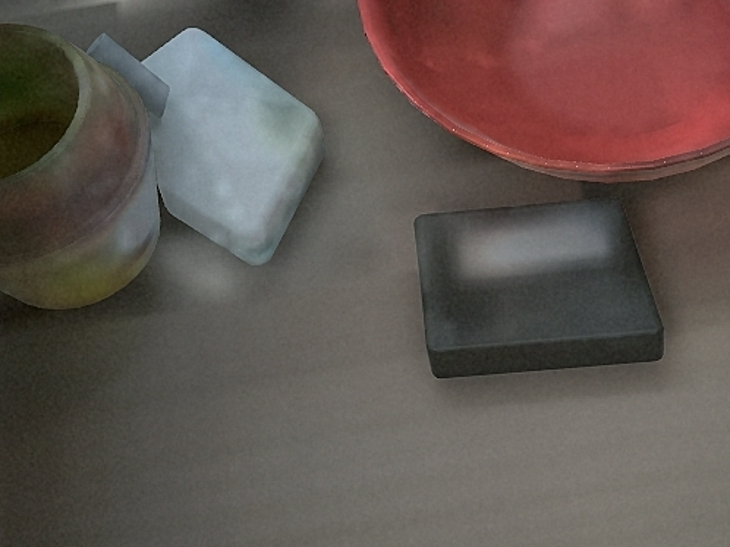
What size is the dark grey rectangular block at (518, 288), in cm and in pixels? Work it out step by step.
True span ~ 6.8 cm
Edges: (420, 298), (647, 277)
Apparent span = sqrt((647 - 420)**2 + (298 - 277)**2) = 228 px
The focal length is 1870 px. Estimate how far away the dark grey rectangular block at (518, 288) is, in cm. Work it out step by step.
Depth = focal length * true span / apparent span = 1870 * 6.8 / 228 = 55.8 cm
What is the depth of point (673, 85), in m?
0.61
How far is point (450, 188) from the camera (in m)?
0.60
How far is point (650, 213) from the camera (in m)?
0.59
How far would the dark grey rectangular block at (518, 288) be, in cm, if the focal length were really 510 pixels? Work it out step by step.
Depth = focal length * true span / apparent span = 510 * 6.8 / 228 = 15.2 cm
